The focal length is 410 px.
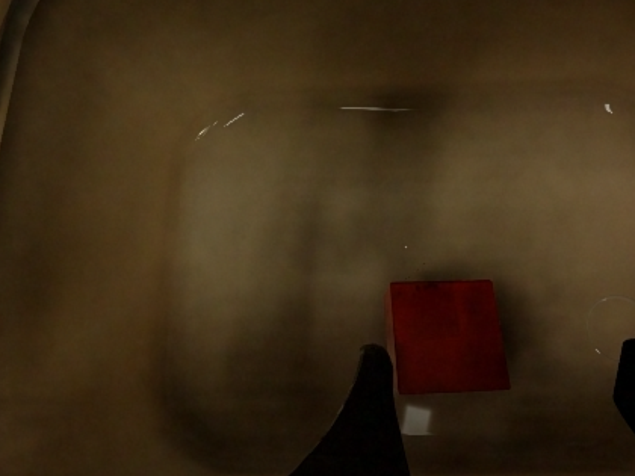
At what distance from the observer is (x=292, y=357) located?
235 millimetres

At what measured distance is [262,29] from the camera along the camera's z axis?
21.7 cm

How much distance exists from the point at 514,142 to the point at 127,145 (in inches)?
8.96

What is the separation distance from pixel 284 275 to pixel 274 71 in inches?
4.81

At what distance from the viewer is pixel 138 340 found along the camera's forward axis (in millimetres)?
218

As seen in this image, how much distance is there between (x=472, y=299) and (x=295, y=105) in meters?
0.169

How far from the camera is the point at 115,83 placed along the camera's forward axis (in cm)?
20.4

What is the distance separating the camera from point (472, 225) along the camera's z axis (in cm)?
24.5

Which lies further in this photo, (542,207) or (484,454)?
(542,207)

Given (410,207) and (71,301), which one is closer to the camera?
(71,301)

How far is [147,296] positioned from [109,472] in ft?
0.279

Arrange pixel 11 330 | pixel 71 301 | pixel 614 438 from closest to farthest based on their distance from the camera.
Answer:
1. pixel 11 330
2. pixel 71 301
3. pixel 614 438

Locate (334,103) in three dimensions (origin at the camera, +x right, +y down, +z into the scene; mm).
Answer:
(12, -89, 271)

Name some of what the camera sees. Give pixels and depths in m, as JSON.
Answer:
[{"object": "red block", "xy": [431, 327], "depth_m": 0.184}]

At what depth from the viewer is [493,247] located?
0.240m

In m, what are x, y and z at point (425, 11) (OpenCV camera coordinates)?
(0.055, -0.114, 0.204)

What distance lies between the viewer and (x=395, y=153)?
262 mm

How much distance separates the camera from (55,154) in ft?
0.554
